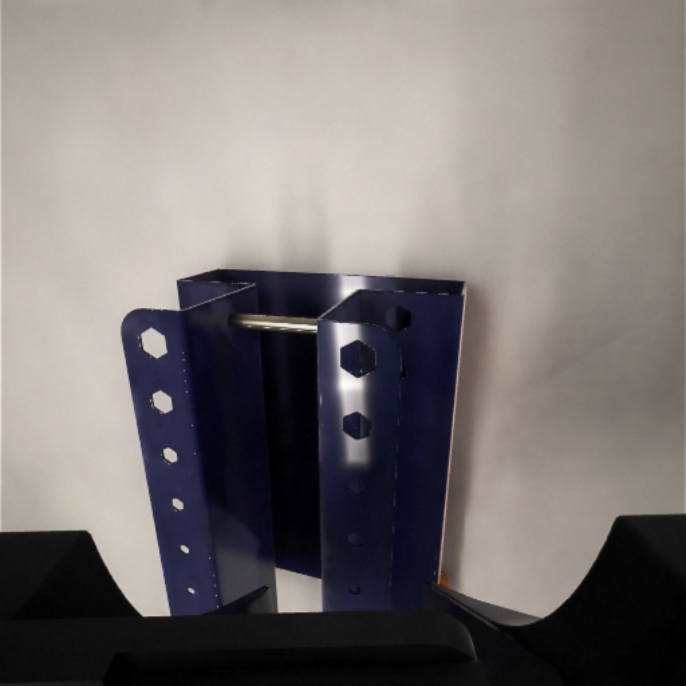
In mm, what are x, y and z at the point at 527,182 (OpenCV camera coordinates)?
(71, -62, 164)

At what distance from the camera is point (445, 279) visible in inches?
7.24

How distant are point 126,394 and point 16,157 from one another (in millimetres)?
144

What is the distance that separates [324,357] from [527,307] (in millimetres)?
101

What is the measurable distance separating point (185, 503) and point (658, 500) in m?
0.200

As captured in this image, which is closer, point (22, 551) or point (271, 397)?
point (22, 551)

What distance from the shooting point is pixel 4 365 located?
0.288 m

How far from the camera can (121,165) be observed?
0.701ft

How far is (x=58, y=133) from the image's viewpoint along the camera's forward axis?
0.219 metres

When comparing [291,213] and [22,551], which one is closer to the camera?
[22,551]

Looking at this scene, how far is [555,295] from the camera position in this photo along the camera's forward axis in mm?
173

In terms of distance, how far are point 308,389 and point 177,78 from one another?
0.157m

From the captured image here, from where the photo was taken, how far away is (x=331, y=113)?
17.7 centimetres

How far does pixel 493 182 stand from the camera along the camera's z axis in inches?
6.57

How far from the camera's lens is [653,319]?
0.165 meters

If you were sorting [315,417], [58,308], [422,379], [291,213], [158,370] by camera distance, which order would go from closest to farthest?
[158,370], [422,379], [291,213], [315,417], [58,308]

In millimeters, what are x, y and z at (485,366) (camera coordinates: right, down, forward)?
(64, 11, 191)
